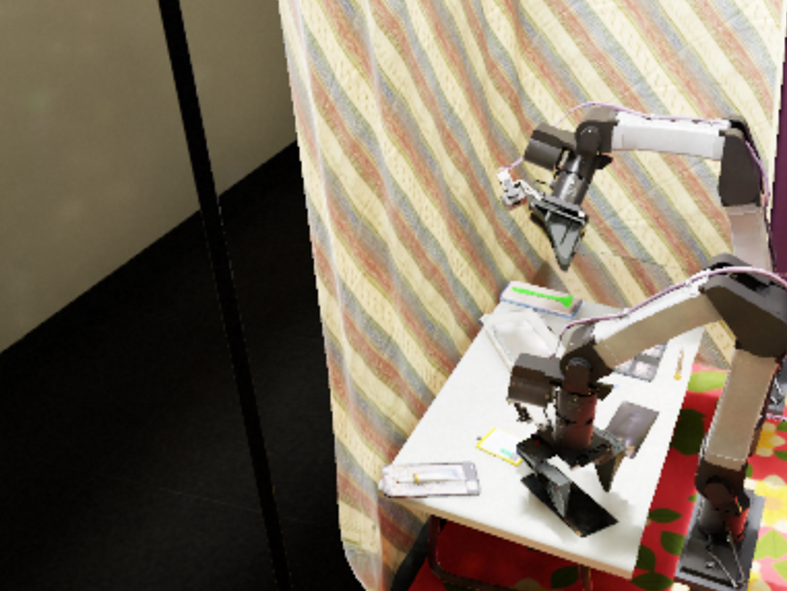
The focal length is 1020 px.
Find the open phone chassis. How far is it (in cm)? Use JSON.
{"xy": [459, 488], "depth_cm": 161.4}
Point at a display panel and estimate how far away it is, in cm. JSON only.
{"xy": [624, 422], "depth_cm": 175.7}
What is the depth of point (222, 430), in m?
2.236
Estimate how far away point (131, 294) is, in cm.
286.0
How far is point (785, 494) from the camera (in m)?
1.837
